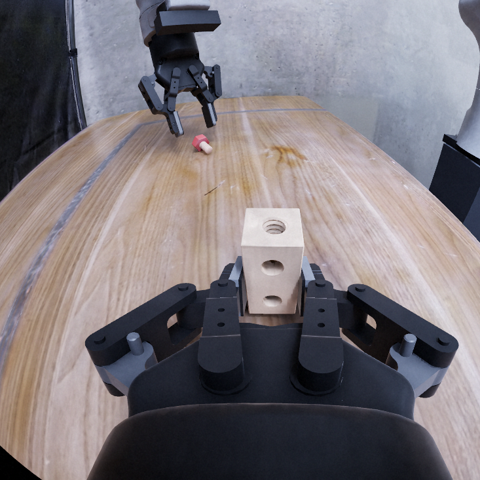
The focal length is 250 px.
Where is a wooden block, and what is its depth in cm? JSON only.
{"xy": [267, 287], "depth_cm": 13.6}
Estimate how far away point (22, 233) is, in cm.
21.4
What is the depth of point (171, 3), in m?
0.213
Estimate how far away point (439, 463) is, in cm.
2.1
